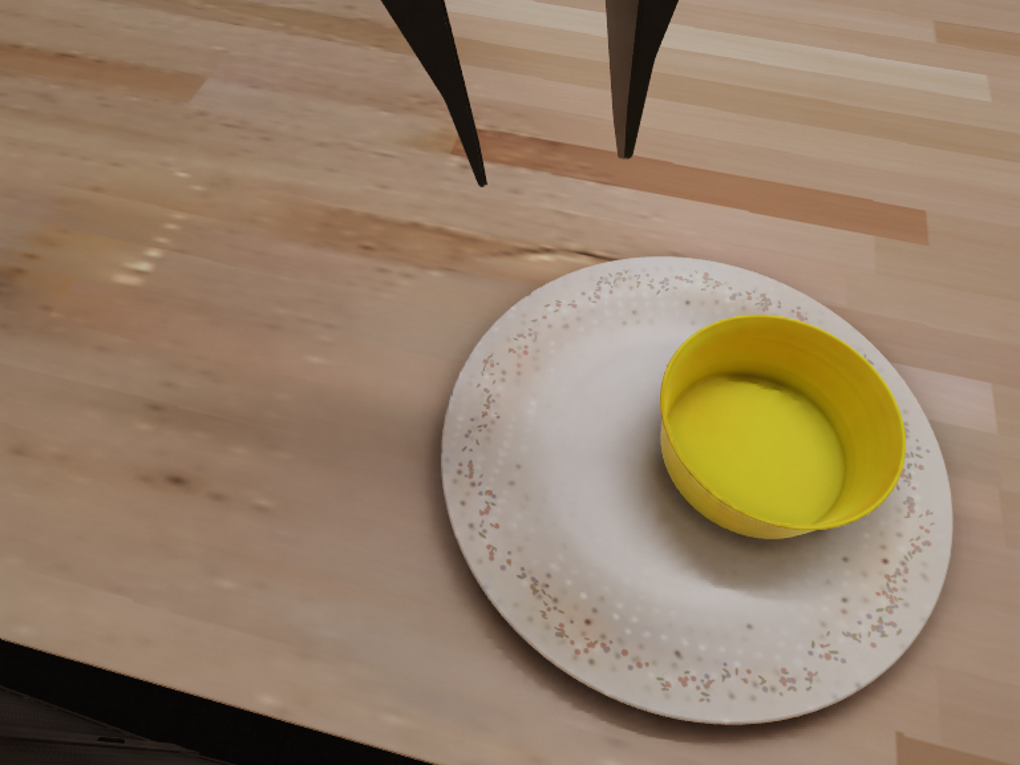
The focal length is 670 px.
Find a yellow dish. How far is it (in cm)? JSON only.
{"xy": [808, 400], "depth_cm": 36.8}
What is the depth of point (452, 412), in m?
0.351
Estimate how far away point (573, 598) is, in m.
0.311
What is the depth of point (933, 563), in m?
0.315
